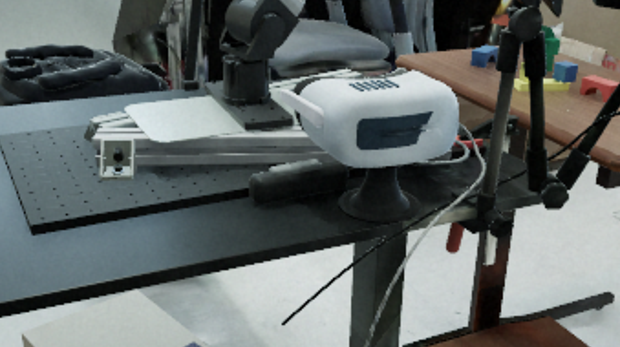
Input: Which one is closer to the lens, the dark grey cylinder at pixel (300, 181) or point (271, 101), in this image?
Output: the dark grey cylinder at pixel (300, 181)
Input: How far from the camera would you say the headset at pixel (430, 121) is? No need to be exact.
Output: about 32 inches
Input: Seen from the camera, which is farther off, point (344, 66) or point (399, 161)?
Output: point (344, 66)
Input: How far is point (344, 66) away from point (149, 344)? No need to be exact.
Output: about 43 inches
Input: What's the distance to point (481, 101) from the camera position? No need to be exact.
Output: about 49 inches
